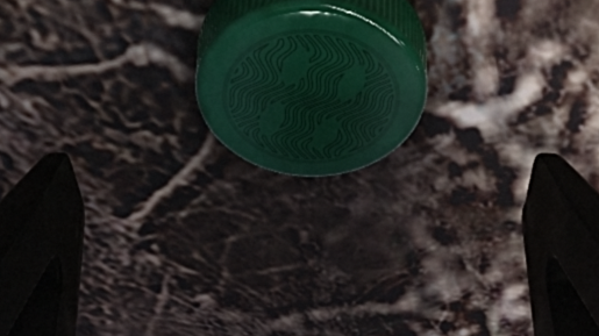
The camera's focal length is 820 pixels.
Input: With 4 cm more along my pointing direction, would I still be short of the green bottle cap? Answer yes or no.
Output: no
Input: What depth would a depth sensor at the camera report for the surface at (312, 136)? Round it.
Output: The surface at (312, 136) sits about 14 cm away.
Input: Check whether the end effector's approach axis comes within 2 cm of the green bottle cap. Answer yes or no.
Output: yes
